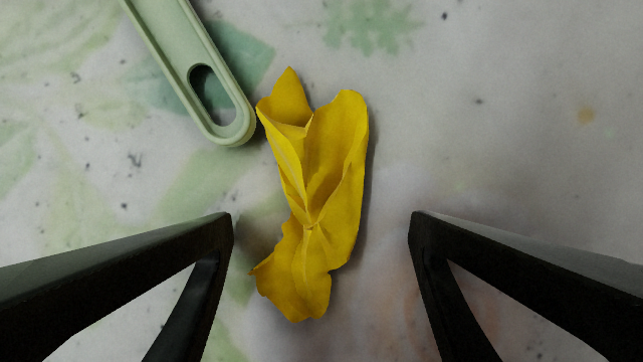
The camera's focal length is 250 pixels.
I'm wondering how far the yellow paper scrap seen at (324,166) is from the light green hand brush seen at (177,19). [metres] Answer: About 0.068 metres.
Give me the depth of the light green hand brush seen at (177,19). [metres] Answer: About 0.081 metres.
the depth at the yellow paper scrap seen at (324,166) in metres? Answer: About 0.077 metres.
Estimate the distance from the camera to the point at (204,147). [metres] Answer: About 0.089 metres.
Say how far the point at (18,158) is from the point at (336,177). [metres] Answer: About 0.114 metres.
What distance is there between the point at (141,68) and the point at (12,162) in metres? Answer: About 0.058 metres.
